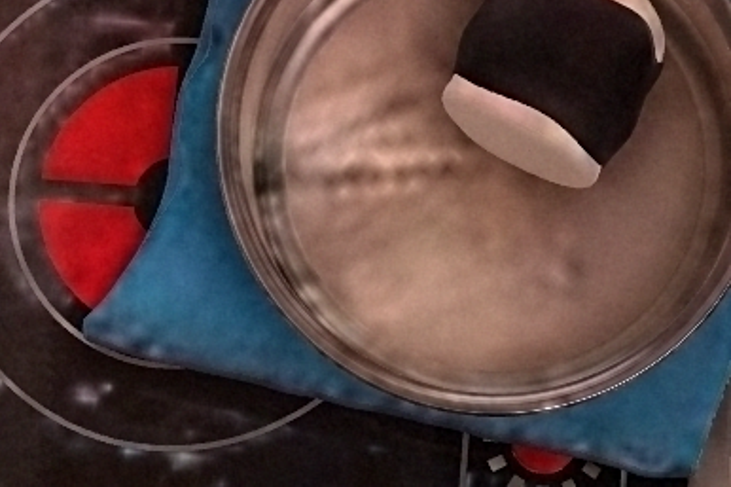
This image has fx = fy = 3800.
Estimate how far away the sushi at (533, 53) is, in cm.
66.9
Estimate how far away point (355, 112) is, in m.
0.69
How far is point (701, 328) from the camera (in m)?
0.68
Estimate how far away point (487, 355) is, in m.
0.68
